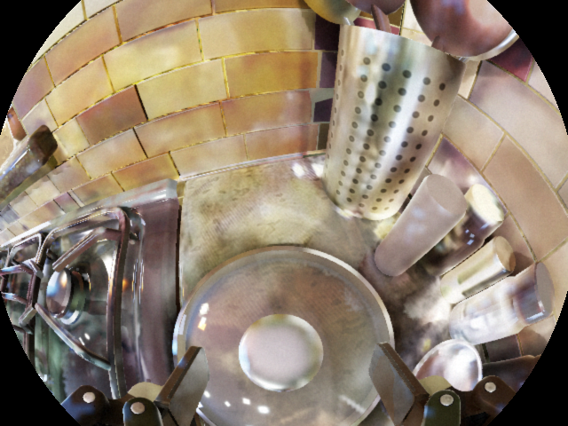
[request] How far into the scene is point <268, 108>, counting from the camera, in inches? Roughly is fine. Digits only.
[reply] 8
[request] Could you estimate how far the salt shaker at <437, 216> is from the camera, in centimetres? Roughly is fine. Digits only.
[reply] 10
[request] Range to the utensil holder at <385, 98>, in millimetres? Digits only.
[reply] 113
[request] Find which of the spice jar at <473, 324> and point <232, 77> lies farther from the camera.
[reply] point <232, 77>
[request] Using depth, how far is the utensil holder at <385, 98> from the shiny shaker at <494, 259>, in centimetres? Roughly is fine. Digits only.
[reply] 15
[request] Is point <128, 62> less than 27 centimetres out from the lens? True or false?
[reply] True.
